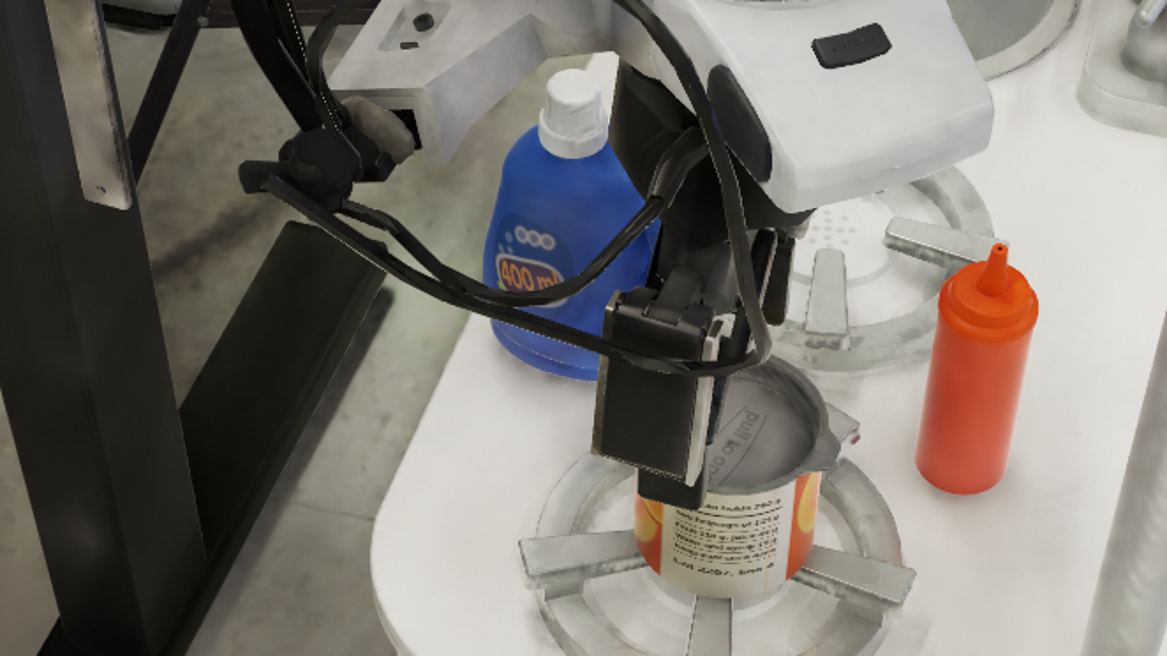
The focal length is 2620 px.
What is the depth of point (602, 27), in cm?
73.4
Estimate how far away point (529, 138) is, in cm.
93.7
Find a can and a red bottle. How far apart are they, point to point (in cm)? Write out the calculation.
Can: pixel (711, 547), depth ≈ 87.7 cm
Red bottle: pixel (981, 447), depth ≈ 94.3 cm
Offset across the image ≈ 10.4 cm
Depth offset = 94.3 - 87.7 = 6.6 cm
Total distance = sqrt(offset across the image^2 + depth offset^2) = sqrt(10.4^2 + 6.6^2) = 12.3 cm
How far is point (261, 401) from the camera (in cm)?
153.7
